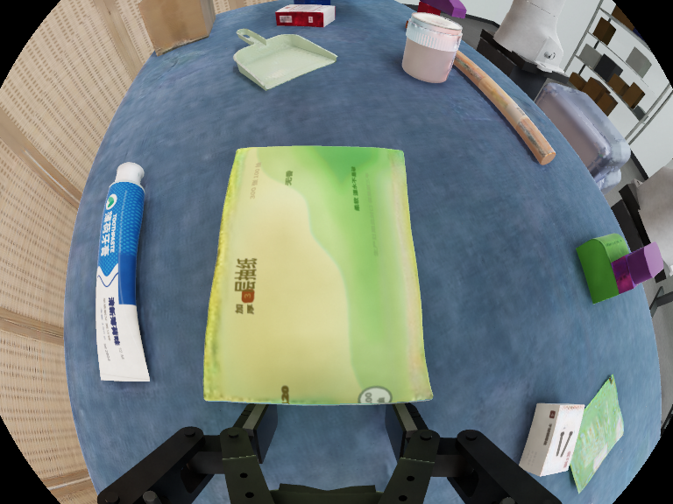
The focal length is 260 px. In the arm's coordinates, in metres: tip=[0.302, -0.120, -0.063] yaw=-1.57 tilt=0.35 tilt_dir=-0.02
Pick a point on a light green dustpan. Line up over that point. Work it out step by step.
Light green dustpan: pixel (252, 59)
Where the gripper would land: (331, 403)
Offset right in the image ≈ -0.126 m
Offset up in the image ≈ 0.421 m
Image right, in the arm's axes = (cos(yaw), sin(yaw)) = (cos(-1.57), sin(-1.57)) = (0.001, -1.000)
Image up, in the arm's axes = (-sin(yaw), cos(yaw)) = (1.000, 0.001)
Move = offset right * image right + offset up * image up = -0.126 * (0.001, -1.000) + 0.421 * (1.000, 0.001) = (0.421, 0.126) m
Goal = tip + move = (0.302, -0.120) + (0.421, 0.126) = (0.723, 0.006) m
Length of the move = sqrt(0.421^2 + 0.126^2) = 0.439 m
Lined up to begin with (within 0.02 m)? 0.439 >= 0.02, so no
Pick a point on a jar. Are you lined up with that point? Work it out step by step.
Jar: pixel (440, 62)
Where the gripper would land: (331, 403)
Offset right in the image ≈ 0.135 m
Offset up in the image ≈ 0.355 m
Image right, in the arm's axes = (cos(yaw), sin(yaw)) = (cos(-1.57), sin(-1.57)) = (0.001, -1.000)
Image up, in the arm's axes = (-sin(yaw), cos(yaw)) = (1.000, 0.001)
Move = offset right * image right + offset up * image up = 0.135 * (0.001, -1.000) + 0.355 * (1.000, 0.001) = (0.355, -0.135) m
Goal = tip + move = (0.302, -0.120) + (0.355, -0.135) = (0.657, -0.255) m
Length of the move = sqrt(0.355^2 + (-0.135)^2) = 0.380 m
Lined up (within 0.02 m)? 0.380 >= 0.02, so no
